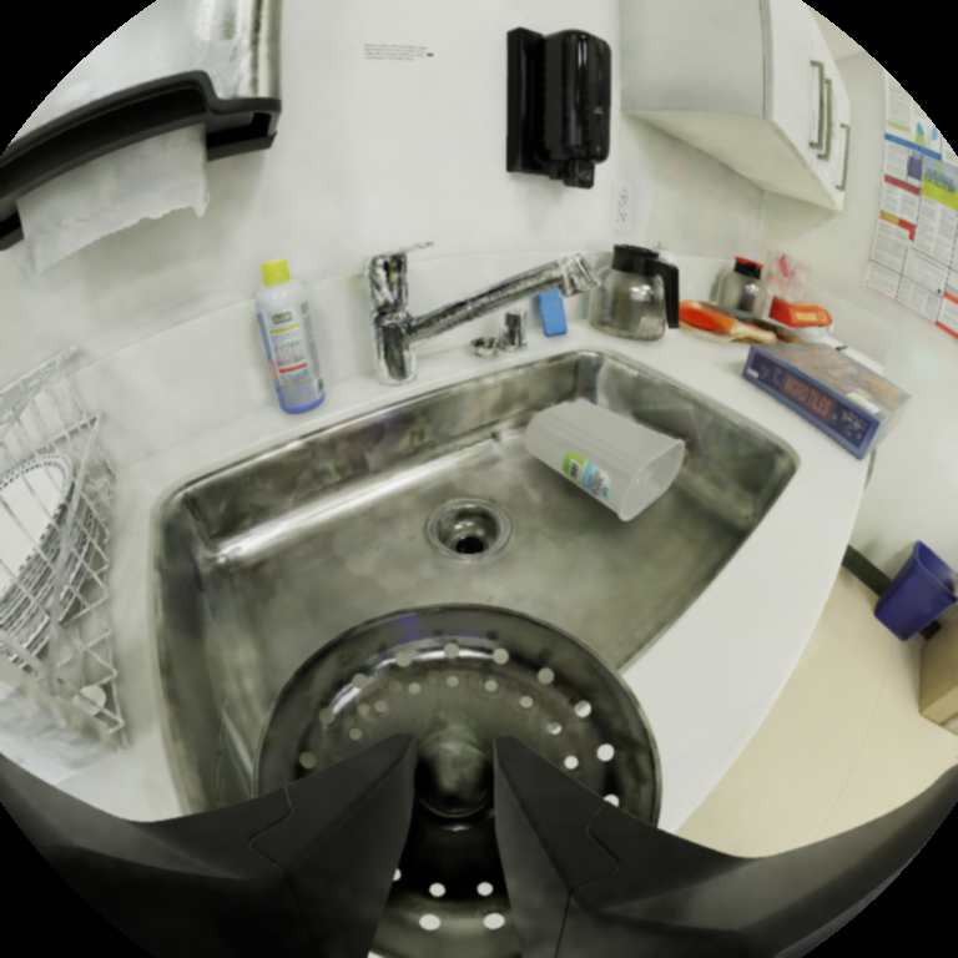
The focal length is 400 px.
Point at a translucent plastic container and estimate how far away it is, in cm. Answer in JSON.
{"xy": [639, 460], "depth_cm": 48.3}
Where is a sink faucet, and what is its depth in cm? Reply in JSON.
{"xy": [384, 277], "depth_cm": 43.3}
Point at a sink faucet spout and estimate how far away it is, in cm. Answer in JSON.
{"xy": [462, 311], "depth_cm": 45.1}
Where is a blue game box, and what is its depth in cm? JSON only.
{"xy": [858, 428], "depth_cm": 39.2}
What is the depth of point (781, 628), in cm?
23.3
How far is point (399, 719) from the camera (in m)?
0.079
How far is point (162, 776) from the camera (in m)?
0.146
